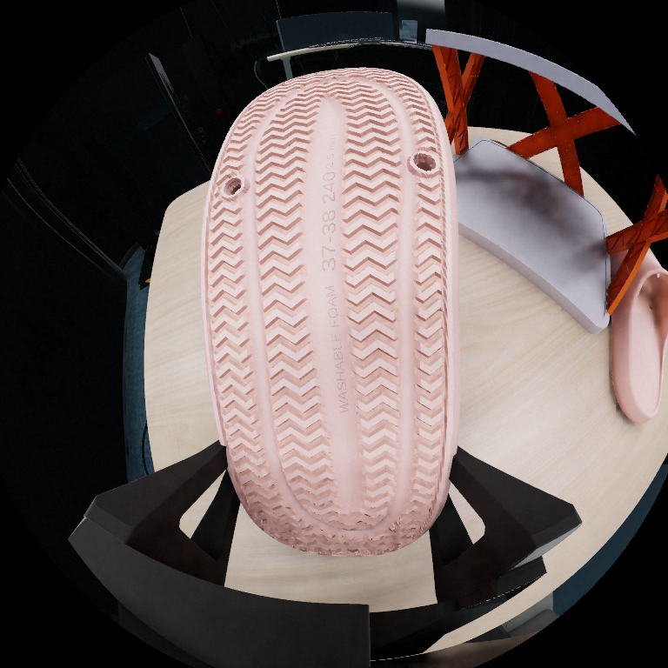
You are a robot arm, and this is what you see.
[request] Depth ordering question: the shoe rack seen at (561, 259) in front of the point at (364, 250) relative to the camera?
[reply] no
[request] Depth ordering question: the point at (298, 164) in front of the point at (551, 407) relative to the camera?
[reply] yes
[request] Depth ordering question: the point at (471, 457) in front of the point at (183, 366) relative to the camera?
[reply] yes
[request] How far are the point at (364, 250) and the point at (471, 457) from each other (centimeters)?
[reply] 7.6 centimetres
